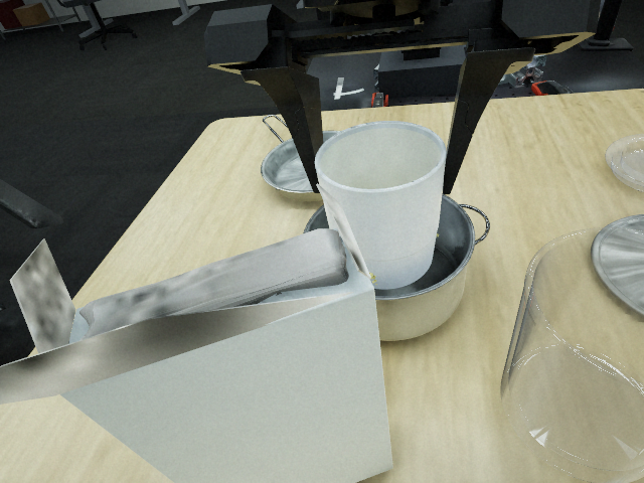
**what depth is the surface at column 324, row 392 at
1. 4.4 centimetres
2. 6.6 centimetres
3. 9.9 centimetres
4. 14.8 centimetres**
4. 14.8 centimetres

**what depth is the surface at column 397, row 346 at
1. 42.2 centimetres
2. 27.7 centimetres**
2. 27.7 centimetres

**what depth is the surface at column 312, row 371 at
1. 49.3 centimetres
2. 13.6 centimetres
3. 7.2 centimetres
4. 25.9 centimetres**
2. 13.6 centimetres

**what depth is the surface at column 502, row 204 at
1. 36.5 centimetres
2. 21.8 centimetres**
1. 36.5 centimetres

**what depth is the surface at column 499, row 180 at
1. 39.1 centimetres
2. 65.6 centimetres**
1. 39.1 centimetres

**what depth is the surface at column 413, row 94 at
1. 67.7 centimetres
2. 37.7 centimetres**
1. 67.7 centimetres

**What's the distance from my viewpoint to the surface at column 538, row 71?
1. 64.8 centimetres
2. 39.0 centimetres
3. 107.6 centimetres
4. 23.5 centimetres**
1. 64.8 centimetres

